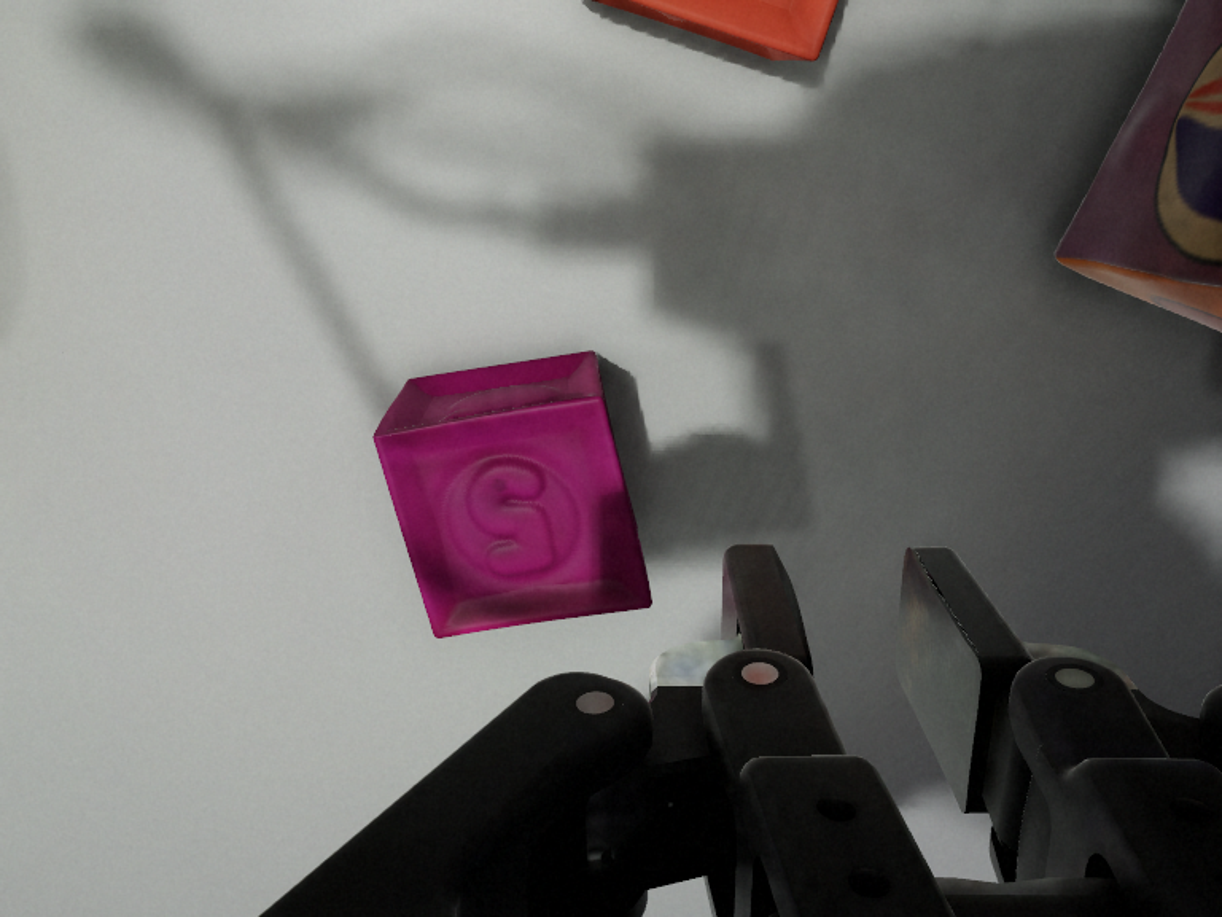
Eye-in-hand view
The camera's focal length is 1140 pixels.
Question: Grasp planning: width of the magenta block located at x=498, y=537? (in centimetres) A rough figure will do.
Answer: 5 cm

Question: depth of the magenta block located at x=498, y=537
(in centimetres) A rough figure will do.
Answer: 27 cm

